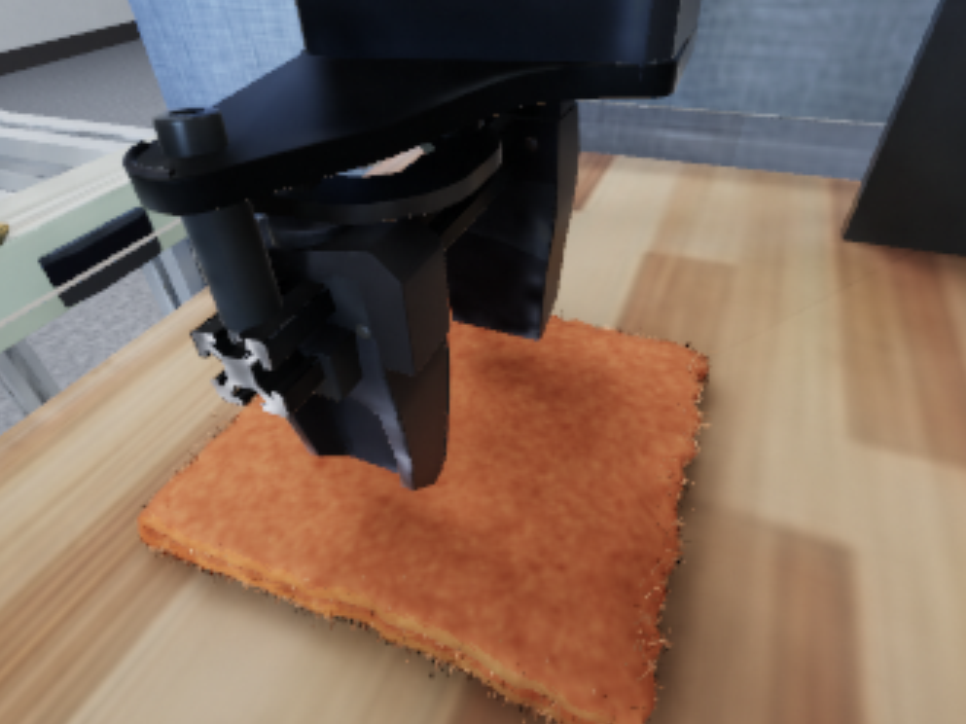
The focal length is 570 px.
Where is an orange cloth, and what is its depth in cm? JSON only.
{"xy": [462, 564], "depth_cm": 10.1}
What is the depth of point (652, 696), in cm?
8.6
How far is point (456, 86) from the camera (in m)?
0.060
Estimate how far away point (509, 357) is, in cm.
14.4
